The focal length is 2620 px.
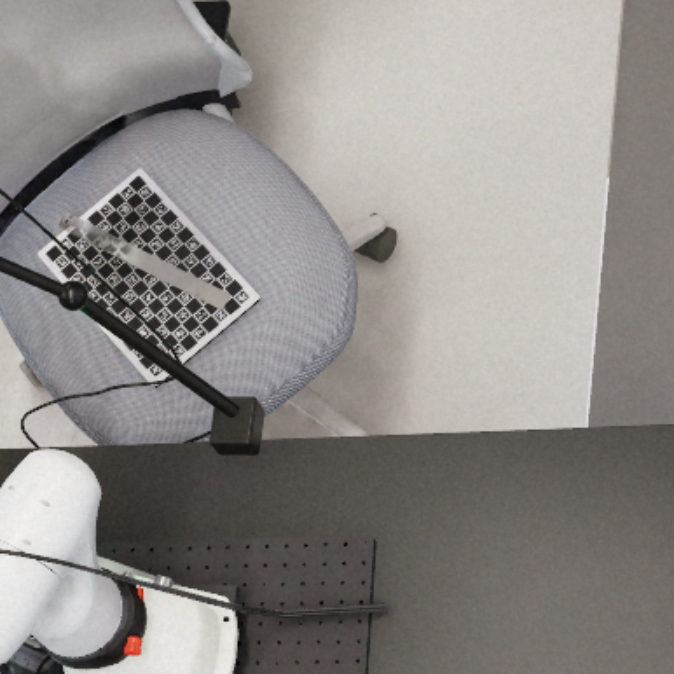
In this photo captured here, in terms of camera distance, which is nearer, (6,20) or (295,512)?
(295,512)

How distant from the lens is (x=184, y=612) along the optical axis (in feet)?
10.227

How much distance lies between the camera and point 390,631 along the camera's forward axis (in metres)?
3.180

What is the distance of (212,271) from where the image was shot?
12.306ft

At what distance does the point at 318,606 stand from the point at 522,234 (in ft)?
3.709

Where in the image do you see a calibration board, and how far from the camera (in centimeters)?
(185,315), 373.1 centimeters

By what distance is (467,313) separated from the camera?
13.576 ft

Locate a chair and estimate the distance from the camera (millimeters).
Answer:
[46,74], 3778 millimeters

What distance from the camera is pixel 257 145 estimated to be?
3.859 meters

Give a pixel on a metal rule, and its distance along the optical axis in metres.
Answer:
[165, 268], 3.769 metres

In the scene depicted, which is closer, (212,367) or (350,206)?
(212,367)

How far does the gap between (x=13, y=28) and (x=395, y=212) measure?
0.798 meters

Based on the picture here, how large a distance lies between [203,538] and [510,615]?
0.412 meters

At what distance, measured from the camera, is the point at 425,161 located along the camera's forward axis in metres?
4.271

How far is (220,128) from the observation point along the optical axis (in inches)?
152.67

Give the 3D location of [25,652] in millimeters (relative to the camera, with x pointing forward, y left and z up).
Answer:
(3236, 385, -390)

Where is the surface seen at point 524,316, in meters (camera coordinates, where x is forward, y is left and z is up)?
(4.110, -0.294, 0.032)

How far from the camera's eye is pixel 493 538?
3196 millimetres

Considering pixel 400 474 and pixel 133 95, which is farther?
pixel 133 95

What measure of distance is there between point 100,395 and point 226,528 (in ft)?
1.625
